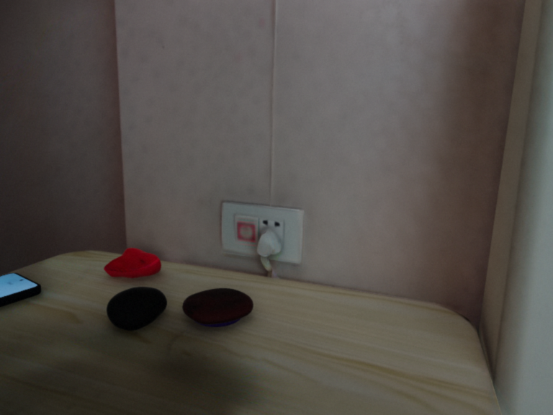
Prompt: For this image, determine the depth of the black-framed smartphone seen at (20, 284). Give it in cm. A rough figure will do. Answer in a sentence.
Response: I'd say 49 cm.

Prompt: How far back from the lens is the point at (489, 336)? Give it in cm. A rough figure will do. Tell me briefly.
Response: Approximately 38 cm.

Prompt: Tell me the distance between the camera and the white plug seen at (271, 244). Give it in cm. A rough figure will do. Answer in a sentence.
Response: That's 52 cm.

Prompt: Using depth, how far is the black-framed smartphone seen at (20, 284) from the point at (515, 41)? Give it in cm. A rough figure will do. Answer in a sentence.
Response: That's roughly 63 cm.

Prompt: how far past the point at (470, 78) is the white wall socket seen at (241, 231), depth-wise
Give it in cm. A rough figure will do. Tell me briefly.
Response: 12 cm farther.

Prompt: Work out which of the point at (515, 41) and the point at (342, 384) is closer to the camera. Tell me briefly.
Response: the point at (342, 384)

Prompt: Looking at this photo, is the point at (511, 184) or the point at (47, 212) farther from where the picture was taken? Answer in a sentence.
Response: The farther one is the point at (47, 212).

Prompt: Please estimate how far the white plug seen at (271, 244) lies from the white wall socket seen at (241, 231). Give it in cm. A rough figure will do. Tell me briefly.
Response: Around 6 cm, point to point.

